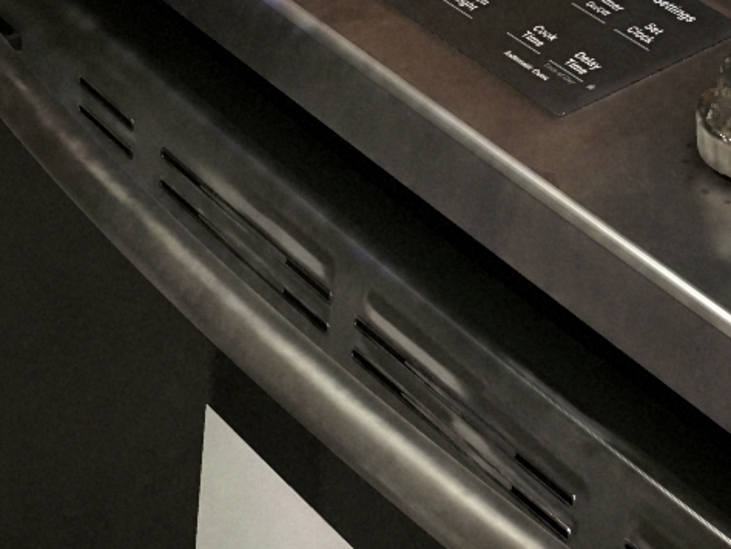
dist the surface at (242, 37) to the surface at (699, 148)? 220 mm
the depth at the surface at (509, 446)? 950 mm
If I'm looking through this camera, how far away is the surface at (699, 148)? 844 mm
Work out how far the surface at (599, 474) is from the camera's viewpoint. 906 mm
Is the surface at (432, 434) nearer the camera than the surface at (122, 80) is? yep
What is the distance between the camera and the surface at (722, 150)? 829 mm
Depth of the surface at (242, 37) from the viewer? 997 mm
